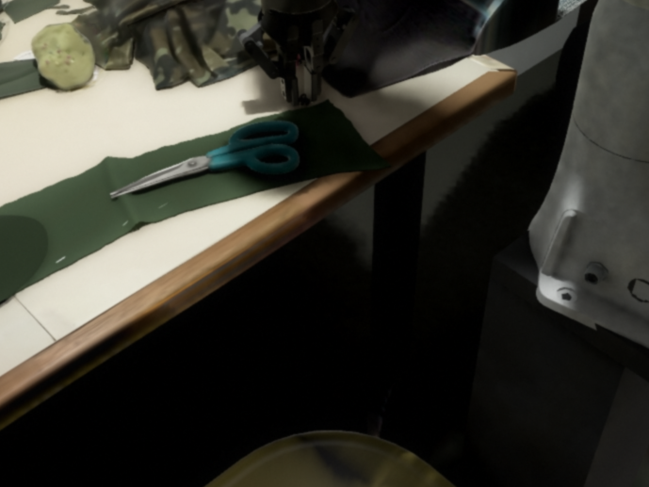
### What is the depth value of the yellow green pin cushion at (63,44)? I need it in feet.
3.3 ft

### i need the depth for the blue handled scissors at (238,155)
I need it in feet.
2.9 ft

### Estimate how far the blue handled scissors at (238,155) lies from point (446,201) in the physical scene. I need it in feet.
3.8 ft

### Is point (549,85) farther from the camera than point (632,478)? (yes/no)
yes

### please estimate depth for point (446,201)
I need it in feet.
6.5 ft

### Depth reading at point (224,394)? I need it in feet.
5.3 ft

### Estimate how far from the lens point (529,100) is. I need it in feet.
7.4 ft

